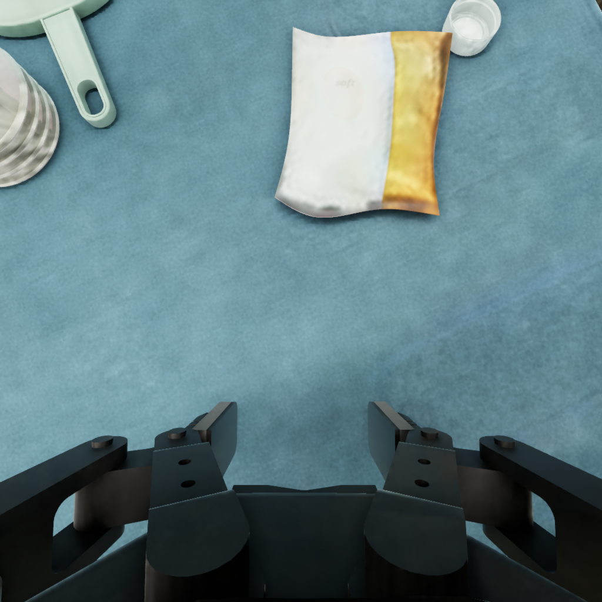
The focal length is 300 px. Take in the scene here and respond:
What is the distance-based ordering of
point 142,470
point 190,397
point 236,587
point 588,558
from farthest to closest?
point 190,397 > point 142,470 > point 588,558 > point 236,587

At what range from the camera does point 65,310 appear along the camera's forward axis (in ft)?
0.630

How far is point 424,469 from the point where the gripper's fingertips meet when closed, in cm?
7.8

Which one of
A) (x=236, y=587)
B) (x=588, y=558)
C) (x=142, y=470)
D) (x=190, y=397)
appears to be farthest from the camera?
(x=190, y=397)

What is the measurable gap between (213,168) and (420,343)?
17.5 centimetres

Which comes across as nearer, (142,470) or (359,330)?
(142,470)

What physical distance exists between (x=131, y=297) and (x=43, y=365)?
0.069 metres

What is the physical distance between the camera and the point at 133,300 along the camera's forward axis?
192mm

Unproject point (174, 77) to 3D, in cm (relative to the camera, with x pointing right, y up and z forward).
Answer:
(-8.5, 15.1, 20.3)

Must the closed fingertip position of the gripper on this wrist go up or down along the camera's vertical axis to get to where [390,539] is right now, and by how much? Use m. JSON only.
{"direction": "up", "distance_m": 0.025}

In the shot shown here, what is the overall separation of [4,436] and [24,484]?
7.19 inches

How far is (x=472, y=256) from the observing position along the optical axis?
0.194 m

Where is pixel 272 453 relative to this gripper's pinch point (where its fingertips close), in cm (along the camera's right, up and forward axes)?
(-1.8, -4.0, 5.5)

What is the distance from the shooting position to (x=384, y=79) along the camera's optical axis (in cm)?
17.5

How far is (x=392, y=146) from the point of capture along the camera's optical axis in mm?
174

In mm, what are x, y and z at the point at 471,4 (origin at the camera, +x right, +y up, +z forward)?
(112, 196, 199)

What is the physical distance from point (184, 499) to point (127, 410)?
16.9 cm

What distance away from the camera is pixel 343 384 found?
18.8cm

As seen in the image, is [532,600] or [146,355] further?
[146,355]

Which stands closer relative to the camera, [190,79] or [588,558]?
[588,558]

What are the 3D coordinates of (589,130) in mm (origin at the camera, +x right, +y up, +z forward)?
(191, 113, 199)

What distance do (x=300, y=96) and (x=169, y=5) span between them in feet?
0.402

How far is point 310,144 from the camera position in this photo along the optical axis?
0.176 m

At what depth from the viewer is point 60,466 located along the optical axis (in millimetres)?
70

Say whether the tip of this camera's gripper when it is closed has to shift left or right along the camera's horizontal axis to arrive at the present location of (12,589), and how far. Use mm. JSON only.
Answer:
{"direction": "left", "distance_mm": 53}

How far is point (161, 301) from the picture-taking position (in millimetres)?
192

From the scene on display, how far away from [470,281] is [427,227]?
0.145 ft
